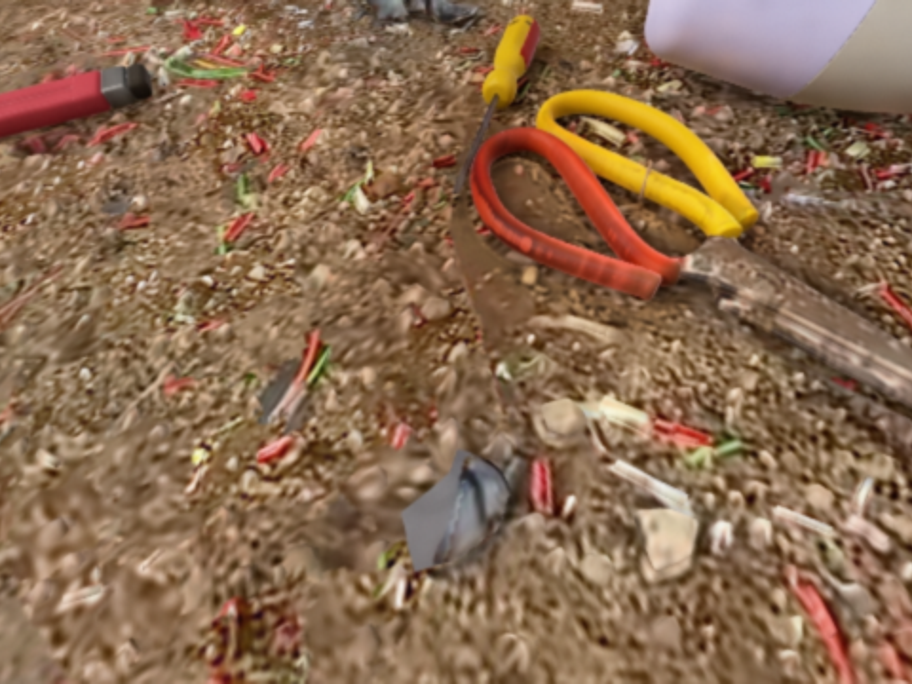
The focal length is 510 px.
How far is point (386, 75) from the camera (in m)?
0.26
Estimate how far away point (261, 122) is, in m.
0.25
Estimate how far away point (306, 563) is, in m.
0.14
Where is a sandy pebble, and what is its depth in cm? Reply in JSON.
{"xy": [557, 422], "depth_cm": 15.3}
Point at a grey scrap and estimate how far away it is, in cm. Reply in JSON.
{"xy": [455, 510], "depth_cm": 14.1}
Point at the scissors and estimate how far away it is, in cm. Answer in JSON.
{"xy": [798, 310], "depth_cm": 16.6}
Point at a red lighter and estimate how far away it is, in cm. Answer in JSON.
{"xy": [25, 109], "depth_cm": 24.3}
